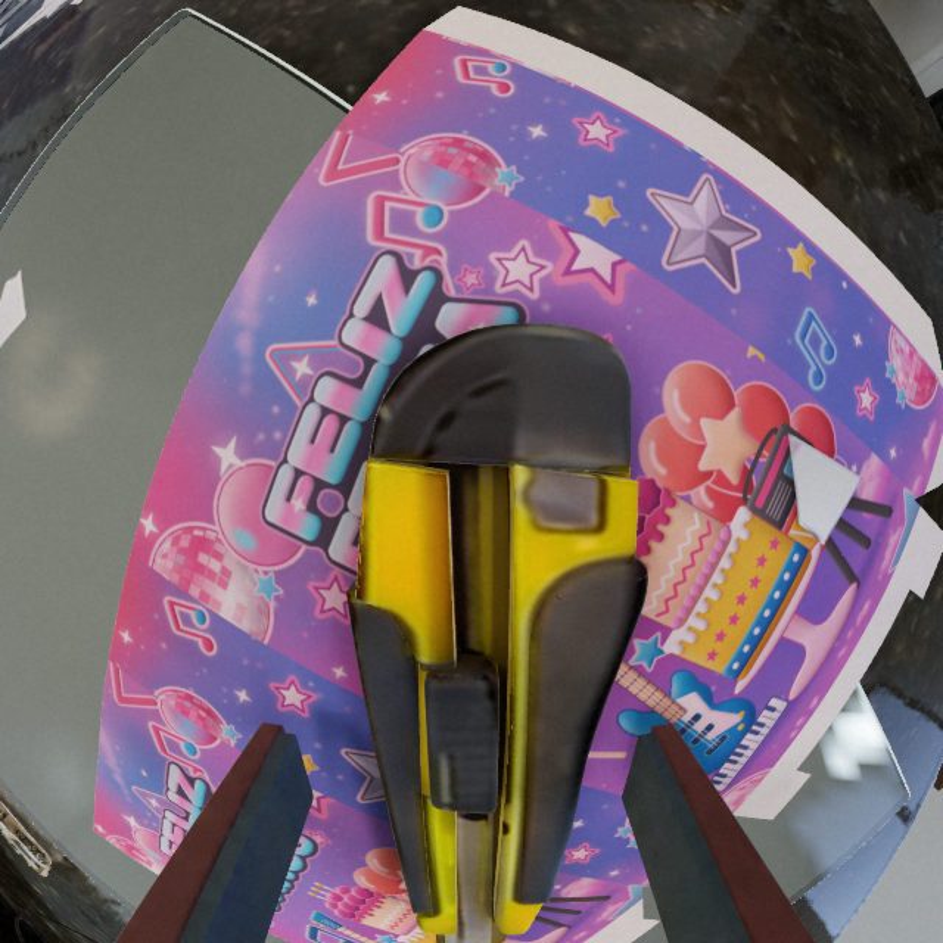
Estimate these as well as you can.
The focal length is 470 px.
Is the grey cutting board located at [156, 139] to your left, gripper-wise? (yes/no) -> Yes.
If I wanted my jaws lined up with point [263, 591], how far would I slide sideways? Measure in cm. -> left by 4.2
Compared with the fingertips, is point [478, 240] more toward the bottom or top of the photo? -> Top.
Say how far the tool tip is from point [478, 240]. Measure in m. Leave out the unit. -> 0.100
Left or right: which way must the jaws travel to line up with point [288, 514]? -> left
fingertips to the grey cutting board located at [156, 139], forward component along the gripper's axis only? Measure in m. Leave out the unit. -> 0.025
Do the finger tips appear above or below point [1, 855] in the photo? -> Above.
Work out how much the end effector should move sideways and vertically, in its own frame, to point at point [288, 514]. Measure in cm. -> left by 3.5, up by 4.6
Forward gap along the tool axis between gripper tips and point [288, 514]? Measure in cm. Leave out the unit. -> 1.4
